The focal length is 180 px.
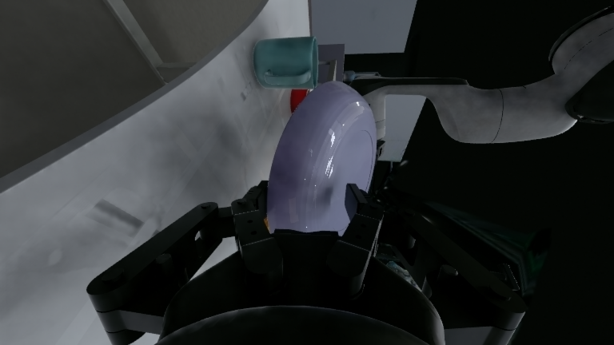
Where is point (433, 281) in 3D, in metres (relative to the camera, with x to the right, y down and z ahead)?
(0.049, 0.042, 0.071)

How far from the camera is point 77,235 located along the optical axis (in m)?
0.109

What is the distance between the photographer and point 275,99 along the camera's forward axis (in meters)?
0.414

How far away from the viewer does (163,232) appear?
82 mm

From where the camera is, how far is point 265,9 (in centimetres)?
33.3

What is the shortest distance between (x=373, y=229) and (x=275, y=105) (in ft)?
1.289

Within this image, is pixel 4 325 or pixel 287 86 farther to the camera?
pixel 287 86

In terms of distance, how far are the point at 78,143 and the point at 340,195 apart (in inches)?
7.37

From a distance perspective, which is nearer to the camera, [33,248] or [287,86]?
[33,248]

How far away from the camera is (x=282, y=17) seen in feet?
1.380

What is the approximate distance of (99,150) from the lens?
116 millimetres

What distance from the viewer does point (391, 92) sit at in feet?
1.431

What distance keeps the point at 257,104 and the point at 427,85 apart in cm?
36.2

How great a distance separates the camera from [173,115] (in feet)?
0.542

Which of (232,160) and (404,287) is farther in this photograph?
(232,160)

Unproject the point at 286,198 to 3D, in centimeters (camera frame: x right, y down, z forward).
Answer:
(-1.5, 1.9, 13.3)

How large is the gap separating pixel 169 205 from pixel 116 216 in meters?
0.041

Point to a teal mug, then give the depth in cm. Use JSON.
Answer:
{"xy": [294, 73], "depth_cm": 28.9}
